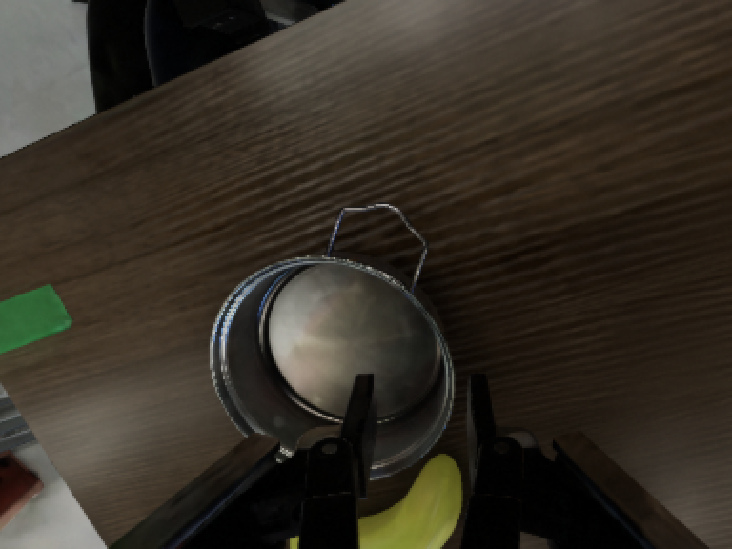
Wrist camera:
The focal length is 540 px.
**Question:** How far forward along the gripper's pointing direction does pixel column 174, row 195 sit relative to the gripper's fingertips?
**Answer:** 0.066m

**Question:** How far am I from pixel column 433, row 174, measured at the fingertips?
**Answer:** 0.085m

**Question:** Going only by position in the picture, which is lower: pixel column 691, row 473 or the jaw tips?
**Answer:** pixel column 691, row 473

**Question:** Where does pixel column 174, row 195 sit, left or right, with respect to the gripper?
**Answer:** left

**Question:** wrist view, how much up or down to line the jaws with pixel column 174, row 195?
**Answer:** 0.057m up

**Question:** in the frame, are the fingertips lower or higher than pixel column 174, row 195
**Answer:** lower

